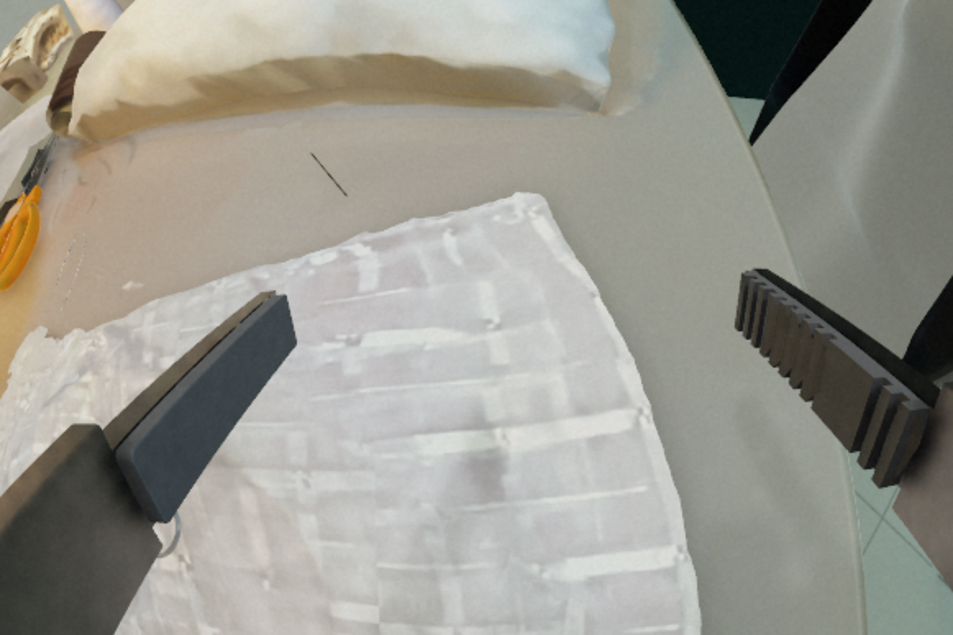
Centering the tool tip on the orange-handled scissors at [17, 251] calls for a sideways translation of 35.6 cm left.
Pointing the TCP at the spot at [235, 447] means moving it in the image down.
The end effector points straight at the spot at [569, 483] after shifting 2.0 cm right and 8.2 cm down.
Relative to the jaws, the side-to-side position of the spot at [287, 12] is 11.3 cm left.
The axial distance from the jaws to the orange-handled scissors at [17, 251] is 16.3 cm.
The TCP must translate sideways to align with the spot at [235, 447], by 11.2 cm left.
